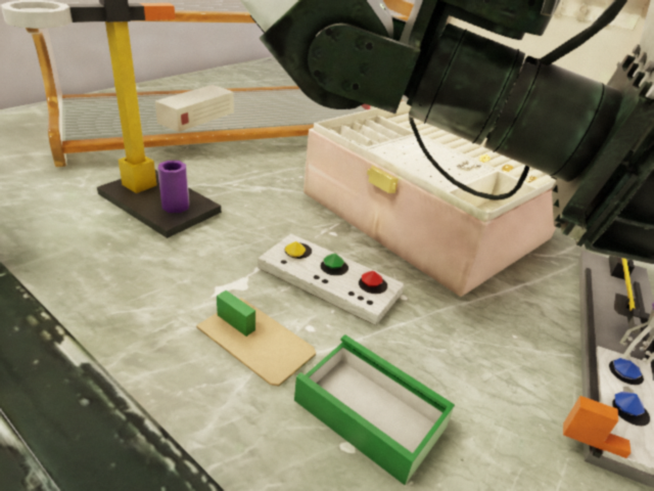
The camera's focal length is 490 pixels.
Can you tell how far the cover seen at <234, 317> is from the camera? 37.8 cm
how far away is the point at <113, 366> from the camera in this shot 34.7 cm
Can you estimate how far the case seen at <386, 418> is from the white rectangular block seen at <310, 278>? 14.3 cm
